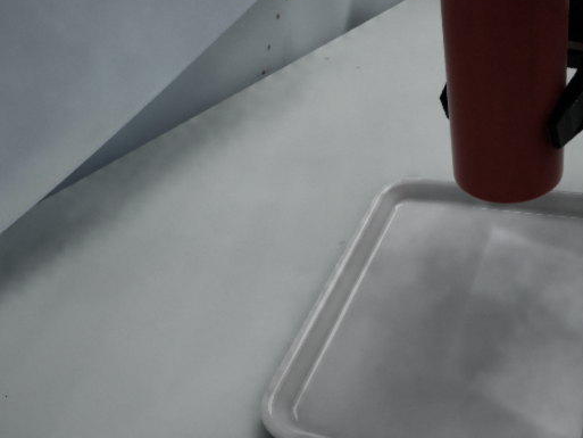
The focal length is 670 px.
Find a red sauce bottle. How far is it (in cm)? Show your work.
Position in the image: (514, 25)
Opposite edges: (445, 75), (567, 75)
Apparent size = 567 − 445 = 122 px
Actual size ≈ 6.8 cm
Depth = focal length × actual size / apparent size = 670 × 6.8 / 122 = 37.3 cm
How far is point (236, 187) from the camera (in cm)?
60.5
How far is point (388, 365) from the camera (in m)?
0.41
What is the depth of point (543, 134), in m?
0.39
